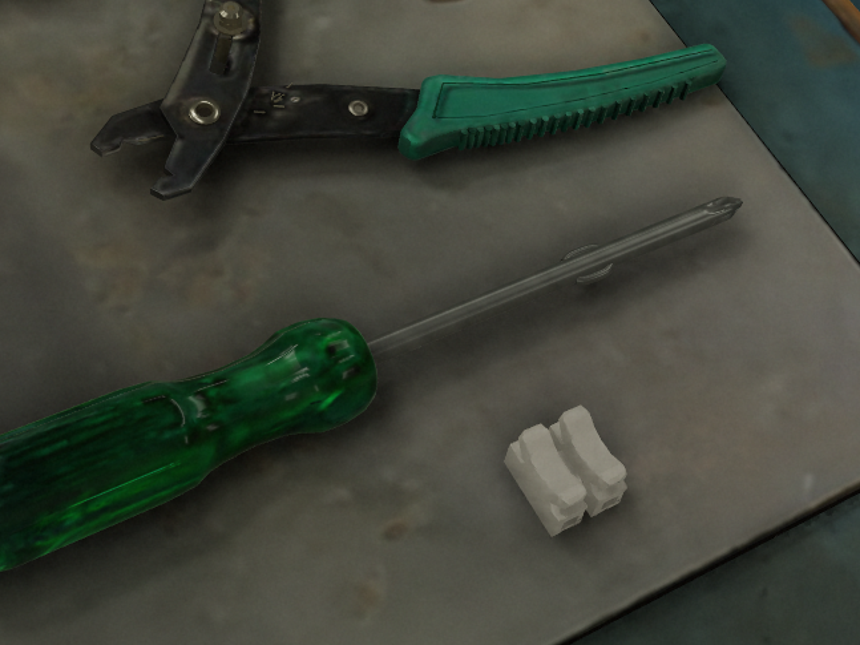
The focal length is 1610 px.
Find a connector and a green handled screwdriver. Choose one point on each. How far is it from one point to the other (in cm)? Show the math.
Connector: pixel (557, 484), depth ≈ 32.0 cm
Green handled screwdriver: pixel (83, 451), depth ≈ 29.6 cm
Offset across the image ≈ 8.7 cm
Depth offset = 32.0 - 29.6 = 2.4 cm
Distance = sqrt(offset across the image^2 + depth offset^2) = sqrt(8.7^2 + 2.4^2) = 9.0 cm
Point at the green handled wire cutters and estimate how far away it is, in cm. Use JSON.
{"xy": [499, 109], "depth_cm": 36.5}
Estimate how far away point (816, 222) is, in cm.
38.0
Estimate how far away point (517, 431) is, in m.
0.338
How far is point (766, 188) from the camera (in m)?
0.382
